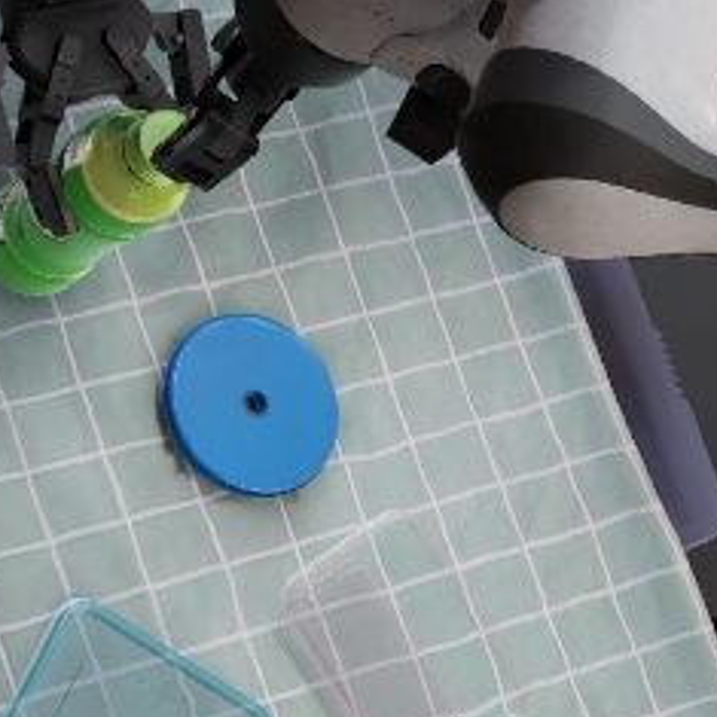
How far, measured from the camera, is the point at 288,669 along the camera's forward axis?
1763mm

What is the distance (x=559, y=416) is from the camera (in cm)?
189.6

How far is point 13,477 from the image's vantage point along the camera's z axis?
67.69 inches

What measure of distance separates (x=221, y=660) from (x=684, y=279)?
101.6cm

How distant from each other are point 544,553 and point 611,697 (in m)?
0.092

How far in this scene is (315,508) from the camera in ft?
5.912

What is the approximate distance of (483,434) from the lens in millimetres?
1869

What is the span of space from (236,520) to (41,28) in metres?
0.317

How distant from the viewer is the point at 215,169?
143.6 centimetres

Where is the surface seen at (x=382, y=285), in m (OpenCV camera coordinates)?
(0.014, -0.043, 1.866)

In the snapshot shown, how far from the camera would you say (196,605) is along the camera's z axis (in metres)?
1.748

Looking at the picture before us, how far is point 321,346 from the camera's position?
183.4 cm

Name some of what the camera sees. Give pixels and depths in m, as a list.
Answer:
- clear plastic container [434, 684]: 1.798 m
- green drink bottle [111, 193]: 1.596 m
- blue round disc [242, 343]: 1.797 m

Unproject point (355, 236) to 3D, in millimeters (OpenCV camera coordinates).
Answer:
(-2, -72, 1866)

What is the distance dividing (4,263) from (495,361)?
1.066 feet
